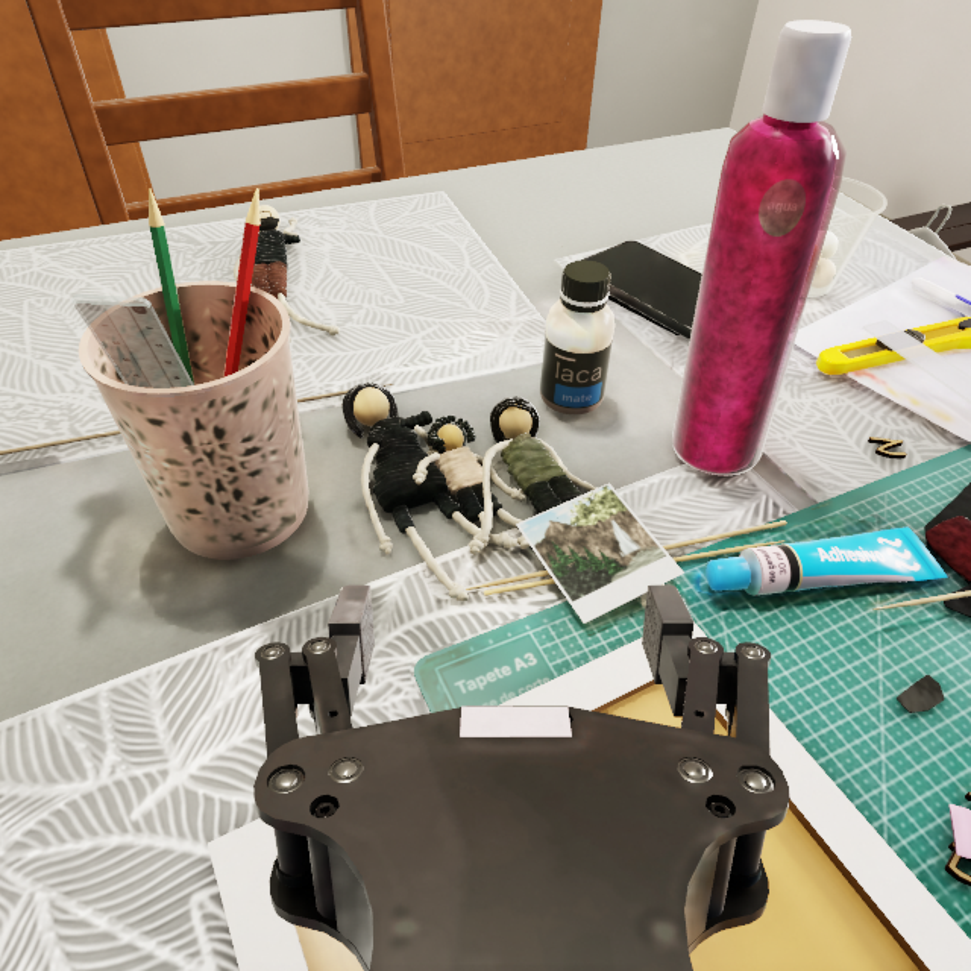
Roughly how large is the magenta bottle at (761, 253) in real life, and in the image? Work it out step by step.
Physical size: about 19.1 cm
Opposite edges: (707, 473), (794, 122)
Size in the image = sqrt((794 - 707)^2 + (473 - 122)^2) = 362 px
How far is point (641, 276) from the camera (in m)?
0.61
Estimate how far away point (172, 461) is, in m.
0.34
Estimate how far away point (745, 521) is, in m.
0.43
